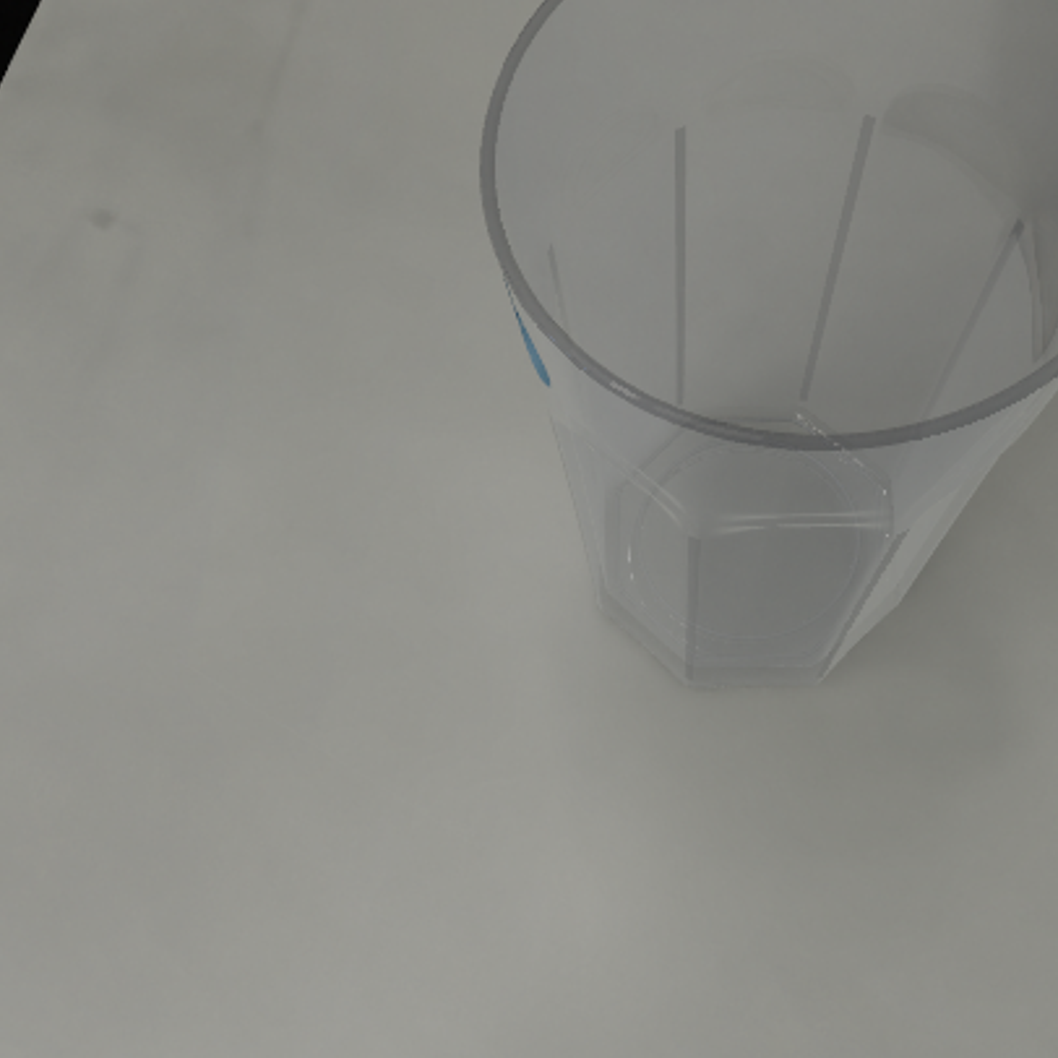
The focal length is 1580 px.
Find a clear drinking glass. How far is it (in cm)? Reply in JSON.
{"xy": [809, 254], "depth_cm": 30.8}
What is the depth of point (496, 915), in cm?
34.0
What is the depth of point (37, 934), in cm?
35.3
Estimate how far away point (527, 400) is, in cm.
37.9
